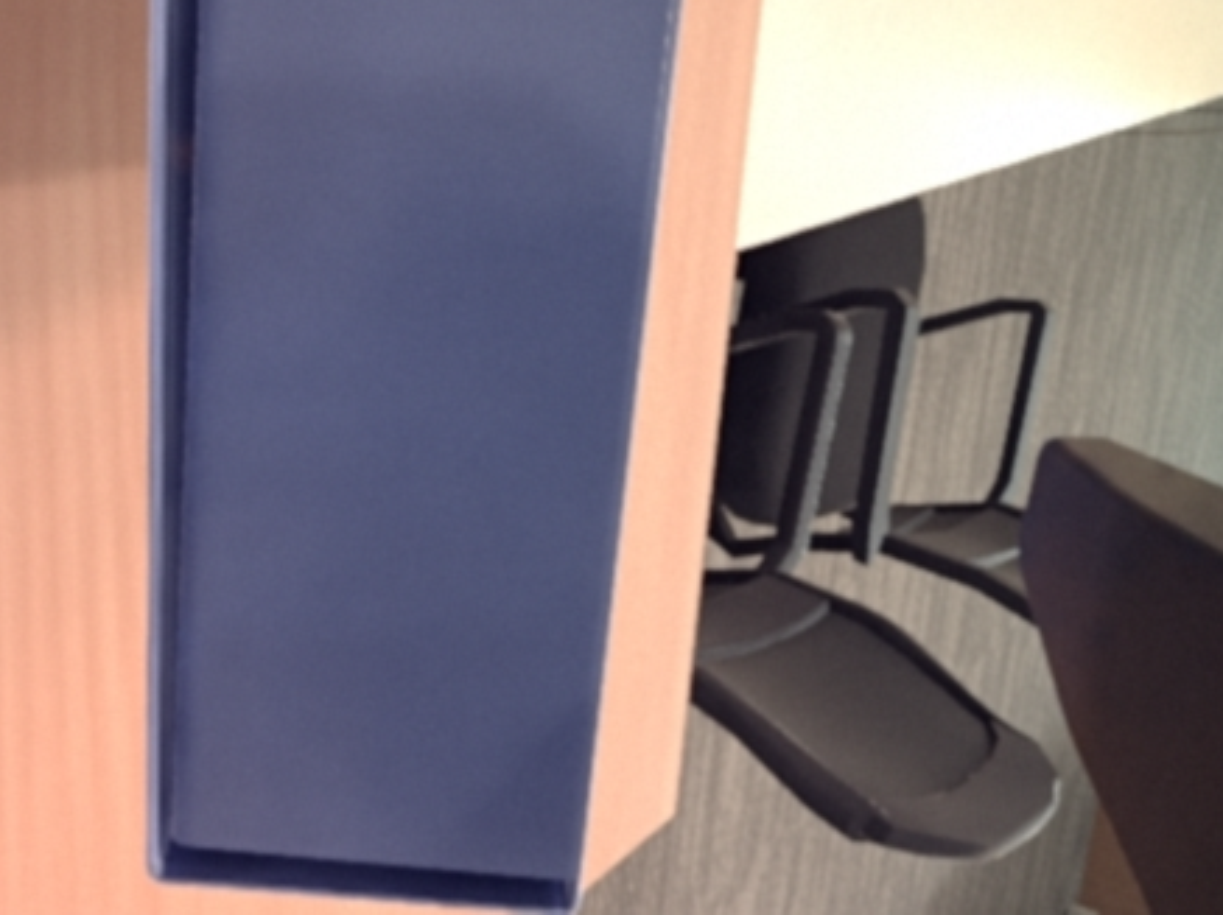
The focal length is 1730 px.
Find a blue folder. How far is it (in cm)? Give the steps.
Location: (368, 85)
Edge pixels: (148, 404), (638, 411)
Span in the image = √((638 - 148)² + (411 - 404)²) = 490 px
Physical span ≈ 3.9 cm
Depth = focal length · physical span / span in the image = 1730 · 3.9 / 490 = 13.8 cm
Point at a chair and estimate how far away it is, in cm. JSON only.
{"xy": [924, 737], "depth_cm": 155.8}
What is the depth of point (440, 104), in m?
0.128
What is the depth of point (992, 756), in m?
1.556
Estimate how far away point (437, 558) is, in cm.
14.0
